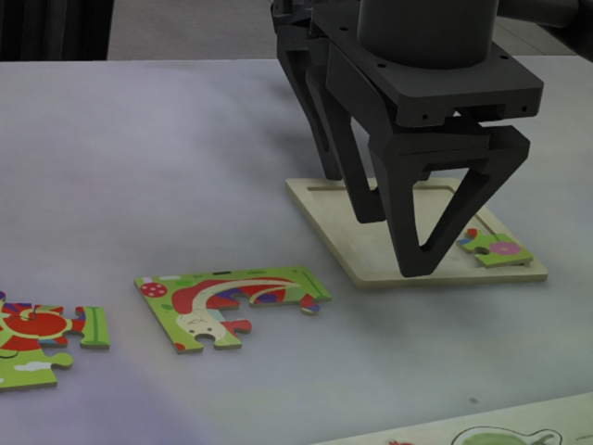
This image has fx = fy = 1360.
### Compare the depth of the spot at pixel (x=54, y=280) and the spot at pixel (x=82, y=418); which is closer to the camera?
the spot at pixel (x=82, y=418)

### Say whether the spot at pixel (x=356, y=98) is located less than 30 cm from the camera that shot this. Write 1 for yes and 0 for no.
0

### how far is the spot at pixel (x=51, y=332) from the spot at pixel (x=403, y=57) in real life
~18.2 cm

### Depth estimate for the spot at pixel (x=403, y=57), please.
~55.3 cm

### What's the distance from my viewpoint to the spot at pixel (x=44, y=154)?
~70.7 cm

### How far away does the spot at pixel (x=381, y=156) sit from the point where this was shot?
~54.8 cm

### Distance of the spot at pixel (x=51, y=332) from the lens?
~55.6 cm

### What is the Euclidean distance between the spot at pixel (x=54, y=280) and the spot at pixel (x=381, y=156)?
~15.8 cm

